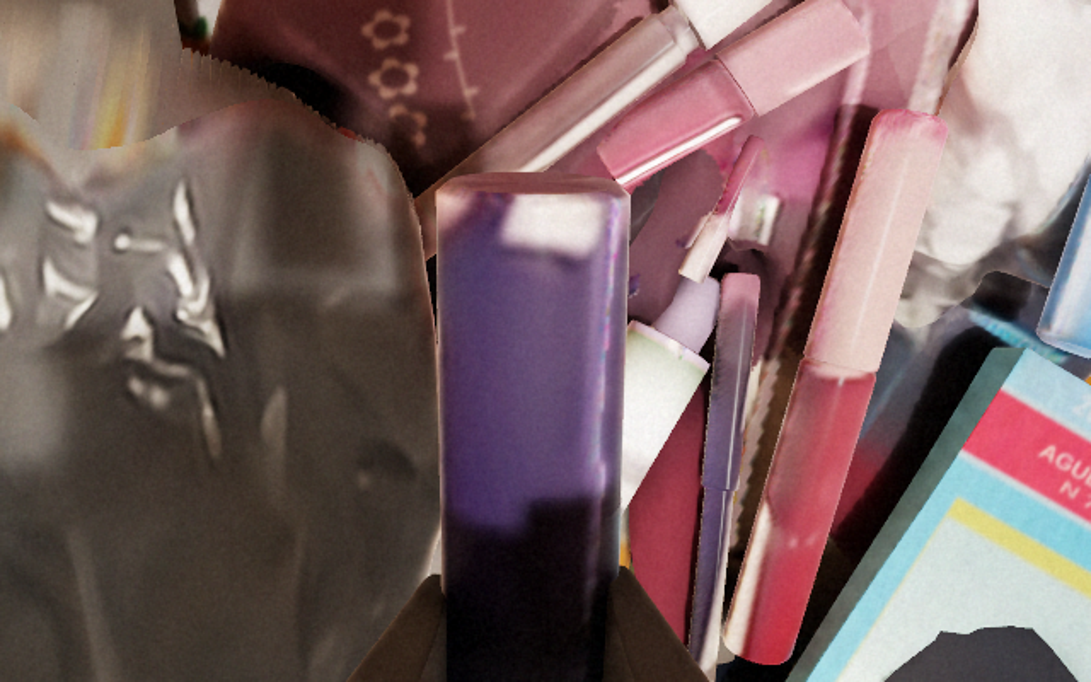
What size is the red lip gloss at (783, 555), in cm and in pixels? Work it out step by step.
Real size ≈ 7.2 cm
Edges: (754, 661), (838, 366)
Size in pixels = √((838 − 754)² + (661 − 366)²) = 307 px
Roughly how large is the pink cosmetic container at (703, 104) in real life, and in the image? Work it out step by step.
Real size ≈ 3.4 cm
Edges: (605, 164), (737, 85)
Size in pixels = √((737 − 605)² + (164 − 85)²) = 154 px
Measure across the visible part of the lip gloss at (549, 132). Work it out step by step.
Real size ≈ 1.3 cm
Edges: (530, 107), (565, 154)
Size in pixels = √((565 − 530)² + (154 − 107)²) = 59 px
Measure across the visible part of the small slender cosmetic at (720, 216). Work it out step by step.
Real size ≈ 3.6 cm
Edges: (690, 278), (760, 138)
Size in pixels = √((760 − 690)² + (278 − 138)²) = 157 px
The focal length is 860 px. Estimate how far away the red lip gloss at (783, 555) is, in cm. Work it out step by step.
Distance from the camera = focal length × real size / size in pixels = 860 × 7.2 / 307 = 20.2 cm
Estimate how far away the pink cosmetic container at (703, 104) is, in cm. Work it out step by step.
Distance from the camera = focal length × real size / size in pixels = 860 × 3.4 / 154 = 19.0 cm
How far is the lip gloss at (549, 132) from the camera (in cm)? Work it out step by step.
Distance from the camera = focal length × real size / size in pixels = 860 × 1.3 / 59 = 18.9 cm
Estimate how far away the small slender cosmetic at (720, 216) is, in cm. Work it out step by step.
Distance from the camera = focal length × real size / size in pixels = 860 × 3.6 / 157 = 19.7 cm
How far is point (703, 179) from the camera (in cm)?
20.0
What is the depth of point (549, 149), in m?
0.189
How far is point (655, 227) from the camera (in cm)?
20.5
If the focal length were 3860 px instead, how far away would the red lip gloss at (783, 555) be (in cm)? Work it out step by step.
Distance from the camera = focal length × real size / size in pixels = 3860 × 7.2 / 307 = 90.5 cm
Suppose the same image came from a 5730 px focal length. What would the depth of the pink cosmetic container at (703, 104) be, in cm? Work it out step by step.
Distance from the camera = focal length × real size / size in pixels = 5730 × 3.4 / 154 = 126.5 cm
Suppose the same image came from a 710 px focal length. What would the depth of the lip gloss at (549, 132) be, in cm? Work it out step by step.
Distance from the camera = focal length × real size / size in pixels = 710 × 1.3 / 59 = 15.6 cm
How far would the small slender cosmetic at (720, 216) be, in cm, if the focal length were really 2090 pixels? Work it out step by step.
Distance from the camera = focal length × real size / size in pixels = 2090 × 3.6 / 157 = 47.9 cm
